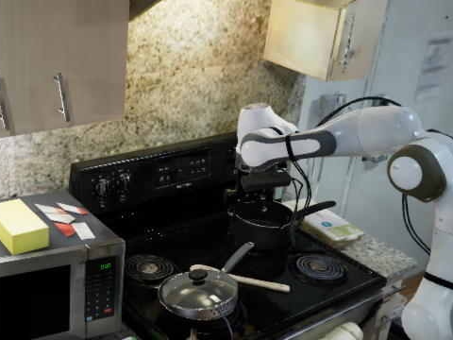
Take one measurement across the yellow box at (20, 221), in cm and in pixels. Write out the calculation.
True span ≈ 10.4 cm
Endpoints: (0, 240), (32, 212)
Span in pixels = √((32 − 0)² + (240 − 212)²) = 43 px
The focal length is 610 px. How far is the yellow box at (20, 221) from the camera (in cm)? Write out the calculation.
Distance = focal length × true span ÷ span in pixels = 610 × 10.4 ÷ 43 = 147.5 cm
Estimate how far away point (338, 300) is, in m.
1.753
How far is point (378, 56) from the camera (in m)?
2.626
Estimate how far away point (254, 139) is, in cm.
150.7
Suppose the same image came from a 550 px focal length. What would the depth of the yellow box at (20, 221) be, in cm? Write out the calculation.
Distance = focal length × true span ÷ span in pixels = 550 × 10.4 ÷ 43 = 133.0 cm
